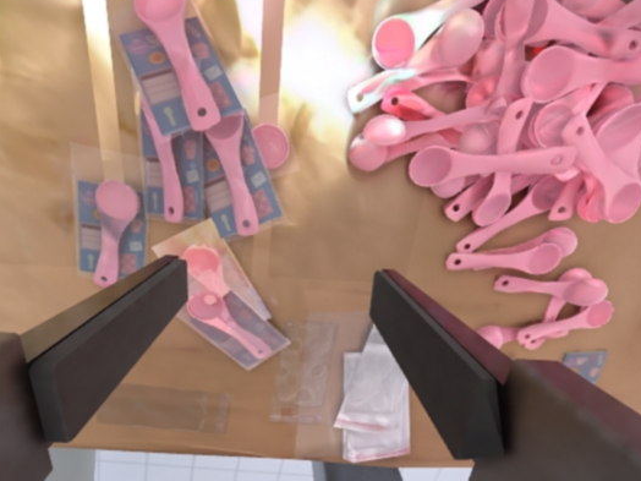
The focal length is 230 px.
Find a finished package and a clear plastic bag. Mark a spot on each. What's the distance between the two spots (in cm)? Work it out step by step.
Finished package: pixel (153, 27), depth ≈ 15.9 cm
Clear plastic bag: pixel (300, 371), depth ≈ 28.0 cm
Difference across the image ≈ 32.9 cm
Depth difference = 28.0 - 15.9 = 12.1 cm
Straight-line distance = √(difference across the image² + depth difference²) = √(32.9² + 12.1²) = 35.1 cm
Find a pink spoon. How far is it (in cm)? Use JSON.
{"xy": [623, 202], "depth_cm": 20.5}
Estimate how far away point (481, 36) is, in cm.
17.9
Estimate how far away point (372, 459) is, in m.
0.328
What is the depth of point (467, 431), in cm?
3.5
